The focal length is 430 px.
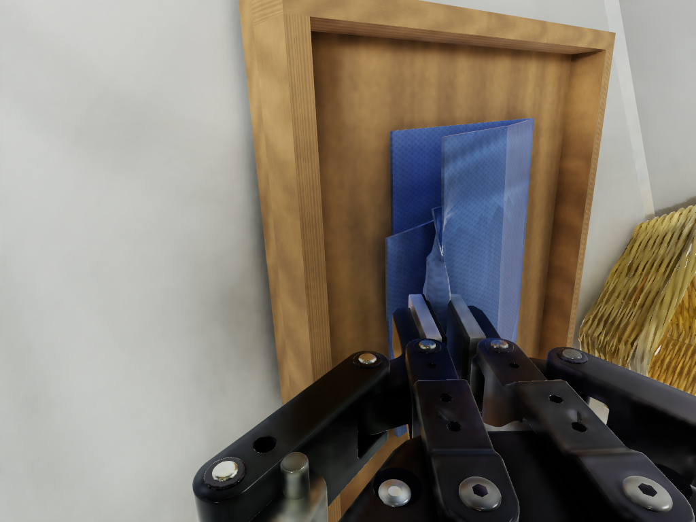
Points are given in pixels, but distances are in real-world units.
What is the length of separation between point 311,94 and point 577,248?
0.194 metres

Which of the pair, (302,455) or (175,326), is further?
(175,326)

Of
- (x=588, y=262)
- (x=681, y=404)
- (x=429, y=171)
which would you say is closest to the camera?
(x=681, y=404)

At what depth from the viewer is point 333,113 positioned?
14.5cm

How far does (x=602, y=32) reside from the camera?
20.7 centimetres

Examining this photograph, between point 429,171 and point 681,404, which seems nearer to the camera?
point 681,404

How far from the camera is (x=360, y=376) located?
0.110 metres

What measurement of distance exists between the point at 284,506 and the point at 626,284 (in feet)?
1.109

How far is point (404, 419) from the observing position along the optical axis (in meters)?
0.119

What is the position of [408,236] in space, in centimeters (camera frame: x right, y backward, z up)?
(2.4, -16.9, 0.9)

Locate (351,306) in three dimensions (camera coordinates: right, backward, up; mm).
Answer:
(1, -171, -18)

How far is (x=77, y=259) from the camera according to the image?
120mm

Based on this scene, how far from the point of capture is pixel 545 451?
8.6 cm

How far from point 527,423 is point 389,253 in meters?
0.084

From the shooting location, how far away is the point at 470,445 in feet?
0.258

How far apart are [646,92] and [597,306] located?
6.27 inches

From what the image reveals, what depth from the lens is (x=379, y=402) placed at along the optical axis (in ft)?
0.374
